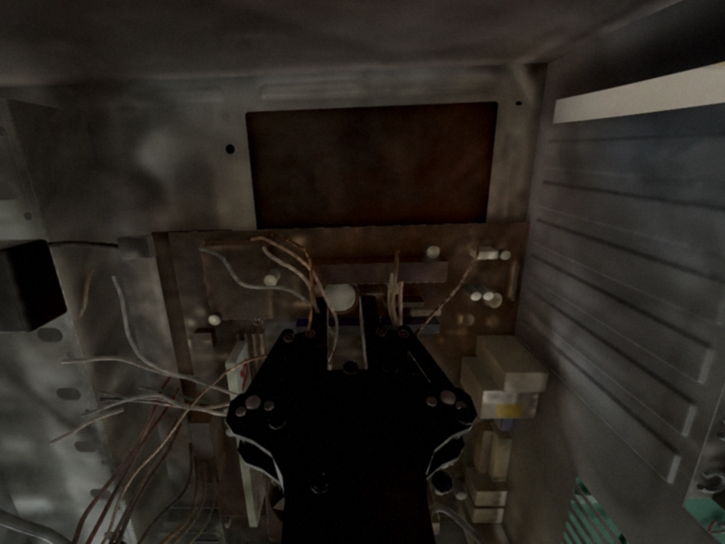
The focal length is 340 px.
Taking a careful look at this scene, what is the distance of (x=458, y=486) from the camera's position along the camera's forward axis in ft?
0.849

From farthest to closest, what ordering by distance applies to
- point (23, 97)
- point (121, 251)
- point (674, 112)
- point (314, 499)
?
point (23, 97) > point (121, 251) > point (674, 112) > point (314, 499)

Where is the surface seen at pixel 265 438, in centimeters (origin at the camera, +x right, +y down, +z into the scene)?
(-3.4, 5.7, 11.3)

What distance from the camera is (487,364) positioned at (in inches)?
8.32

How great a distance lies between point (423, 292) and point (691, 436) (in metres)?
0.124

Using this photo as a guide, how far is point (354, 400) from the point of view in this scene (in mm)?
126

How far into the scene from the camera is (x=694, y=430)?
119 mm

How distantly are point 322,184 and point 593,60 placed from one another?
13.6cm

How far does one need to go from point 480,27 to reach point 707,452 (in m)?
0.162

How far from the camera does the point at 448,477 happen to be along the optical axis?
4.07 inches

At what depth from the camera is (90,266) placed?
0.174 metres

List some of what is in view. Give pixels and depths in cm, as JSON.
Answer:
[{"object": "cable connector", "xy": [133, 245], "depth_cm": 14.2}]

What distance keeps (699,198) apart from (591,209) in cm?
4.3

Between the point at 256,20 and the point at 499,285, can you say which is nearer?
the point at 256,20

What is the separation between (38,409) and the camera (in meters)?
0.176

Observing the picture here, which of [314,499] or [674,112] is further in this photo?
[674,112]

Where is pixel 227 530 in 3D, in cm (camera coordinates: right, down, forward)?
(-11.5, 21.6, 27.4)

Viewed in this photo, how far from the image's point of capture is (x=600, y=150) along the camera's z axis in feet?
0.493
